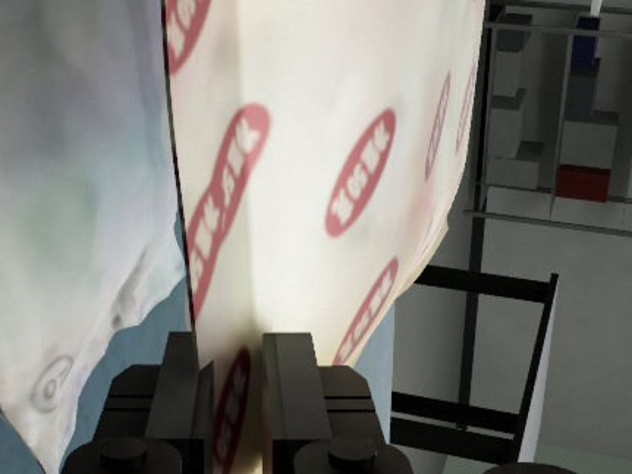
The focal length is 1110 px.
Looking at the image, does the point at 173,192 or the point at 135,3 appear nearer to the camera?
the point at 135,3

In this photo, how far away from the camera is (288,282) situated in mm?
160

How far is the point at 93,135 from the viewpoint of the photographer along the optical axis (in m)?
0.234

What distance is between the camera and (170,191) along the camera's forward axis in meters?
0.277

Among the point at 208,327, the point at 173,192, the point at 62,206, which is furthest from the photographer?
the point at 173,192

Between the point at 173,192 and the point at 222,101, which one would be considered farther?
the point at 173,192

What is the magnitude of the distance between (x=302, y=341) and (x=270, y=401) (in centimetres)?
2.0

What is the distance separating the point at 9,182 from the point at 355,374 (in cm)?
9.4

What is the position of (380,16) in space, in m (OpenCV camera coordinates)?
(0.010, -0.032, 0.165)

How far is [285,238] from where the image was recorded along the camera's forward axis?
0.520 ft

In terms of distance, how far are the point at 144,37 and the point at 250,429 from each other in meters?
0.120

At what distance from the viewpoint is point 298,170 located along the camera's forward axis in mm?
158

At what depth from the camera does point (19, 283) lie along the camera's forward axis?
0.224 m

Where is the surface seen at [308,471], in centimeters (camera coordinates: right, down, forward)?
(-0.1, 2.4, 11.3)

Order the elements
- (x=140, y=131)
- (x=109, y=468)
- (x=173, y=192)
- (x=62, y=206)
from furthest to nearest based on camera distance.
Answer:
(x=173, y=192) > (x=140, y=131) > (x=62, y=206) > (x=109, y=468)

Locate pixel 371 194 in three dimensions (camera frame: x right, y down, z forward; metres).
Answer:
(0.009, -0.007, 0.172)

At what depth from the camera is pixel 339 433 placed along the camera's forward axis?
133mm

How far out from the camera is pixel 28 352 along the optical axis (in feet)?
0.768

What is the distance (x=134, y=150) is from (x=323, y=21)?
0.109 m

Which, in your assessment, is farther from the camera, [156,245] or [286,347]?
[156,245]

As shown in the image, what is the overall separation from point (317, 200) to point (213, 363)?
0.032 metres

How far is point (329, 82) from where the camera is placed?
0.159m

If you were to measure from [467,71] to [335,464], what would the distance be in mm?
131
